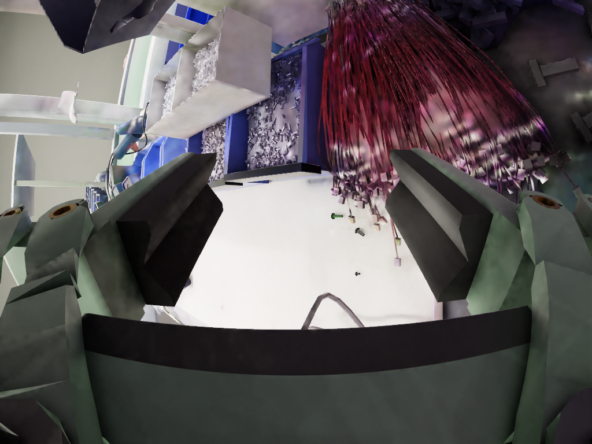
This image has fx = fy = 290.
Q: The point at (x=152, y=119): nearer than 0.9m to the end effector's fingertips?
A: Yes.
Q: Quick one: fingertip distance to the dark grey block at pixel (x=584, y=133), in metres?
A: 0.218
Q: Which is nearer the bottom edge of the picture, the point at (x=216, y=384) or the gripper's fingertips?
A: The point at (x=216, y=384).
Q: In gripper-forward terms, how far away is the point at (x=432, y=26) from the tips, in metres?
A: 0.121
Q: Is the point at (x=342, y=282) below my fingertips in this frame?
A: Yes.
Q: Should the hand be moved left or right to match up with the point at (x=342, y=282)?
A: right
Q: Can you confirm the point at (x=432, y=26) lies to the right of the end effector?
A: Yes.
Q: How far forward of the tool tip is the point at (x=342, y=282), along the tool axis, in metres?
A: 0.141
